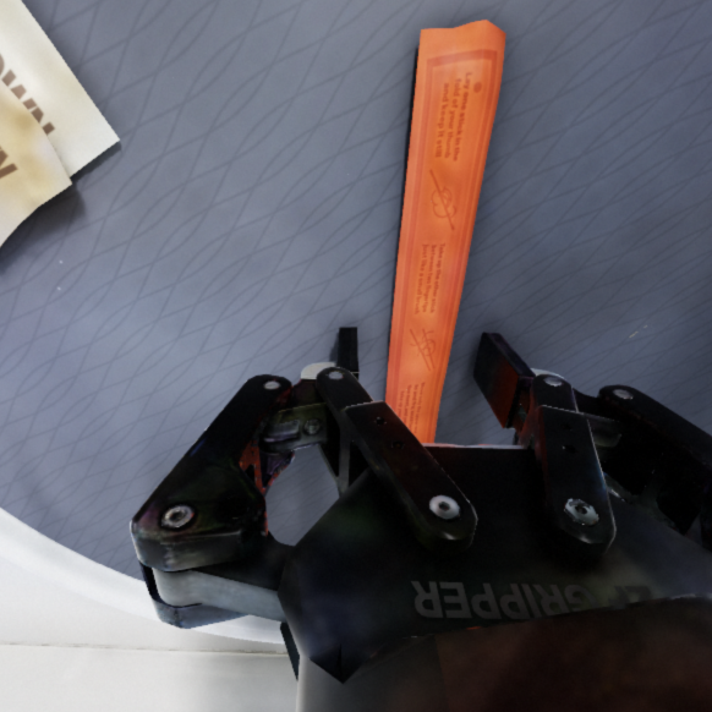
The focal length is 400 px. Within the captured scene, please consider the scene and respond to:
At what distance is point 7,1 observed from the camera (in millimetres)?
112

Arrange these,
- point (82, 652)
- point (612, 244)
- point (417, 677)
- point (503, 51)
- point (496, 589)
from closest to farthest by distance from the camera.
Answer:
point (417, 677), point (496, 589), point (503, 51), point (612, 244), point (82, 652)

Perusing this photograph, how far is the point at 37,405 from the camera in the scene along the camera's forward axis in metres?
0.173

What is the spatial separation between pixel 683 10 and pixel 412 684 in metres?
0.182

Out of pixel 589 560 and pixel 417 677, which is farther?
pixel 589 560

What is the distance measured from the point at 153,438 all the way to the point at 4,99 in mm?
131

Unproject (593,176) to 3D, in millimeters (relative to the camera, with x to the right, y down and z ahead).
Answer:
(82, -62, 141)

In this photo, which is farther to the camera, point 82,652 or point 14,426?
point 82,652

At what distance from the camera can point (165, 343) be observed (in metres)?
0.162

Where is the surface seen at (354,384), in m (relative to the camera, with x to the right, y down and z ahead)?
(-0.001, 0.008, 0.116)

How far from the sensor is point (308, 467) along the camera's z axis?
19.4cm

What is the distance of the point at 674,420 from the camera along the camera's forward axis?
0.108m

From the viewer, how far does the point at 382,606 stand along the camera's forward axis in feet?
0.203

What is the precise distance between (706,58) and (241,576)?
19.2 cm

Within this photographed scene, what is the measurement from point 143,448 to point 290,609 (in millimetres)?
149

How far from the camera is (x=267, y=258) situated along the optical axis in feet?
0.488

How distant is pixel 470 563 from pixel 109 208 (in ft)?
0.503

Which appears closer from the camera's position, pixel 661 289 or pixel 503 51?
pixel 503 51

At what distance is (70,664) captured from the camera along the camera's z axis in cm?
27.3

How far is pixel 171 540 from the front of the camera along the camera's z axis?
68 millimetres

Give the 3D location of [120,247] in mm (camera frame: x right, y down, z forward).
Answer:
(-85, -39, 145)

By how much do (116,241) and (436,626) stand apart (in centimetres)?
15.3

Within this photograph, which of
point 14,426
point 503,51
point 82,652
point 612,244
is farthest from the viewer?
point 82,652
